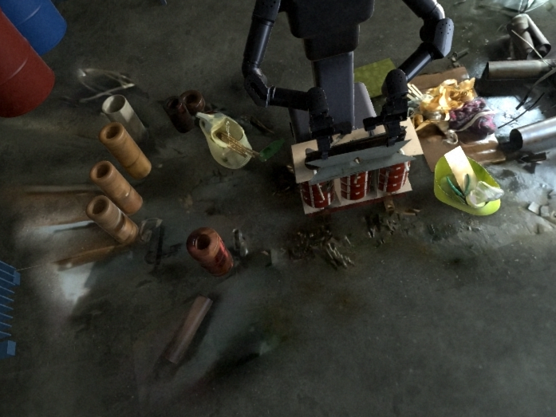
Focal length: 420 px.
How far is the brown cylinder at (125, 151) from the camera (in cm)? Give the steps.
Actual span ~ 41.3 cm
Endpoints: (105, 126), (146, 176)
Span in pixels = sqrt((146 - 105)**2 + (176 - 126)**2) = 65 px
Depth = focal length * actual span / span in pixels = 420 * 41.3 / 65 = 266.9 cm
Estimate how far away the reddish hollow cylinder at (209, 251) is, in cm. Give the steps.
Actual span ~ 17.2 cm
Endpoints: (198, 263), (221, 240)
Span in pixels = sqrt((221 - 198)**2 + (263 - 240)**2) = 33 px
Depth = focal length * actual span / span in pixels = 420 * 17.2 / 33 = 218.9 cm
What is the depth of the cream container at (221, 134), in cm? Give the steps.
Actual span ~ 39.4 cm
Endpoints: (205, 112), (244, 164)
Span in pixels = sqrt((244 - 205)**2 + (164 - 112)**2) = 65 px
Depth = focal length * actual span / span in pixels = 420 * 39.4 / 65 = 254.6 cm
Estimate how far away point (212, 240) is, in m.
2.139
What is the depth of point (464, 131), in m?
2.456
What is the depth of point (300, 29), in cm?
163.0
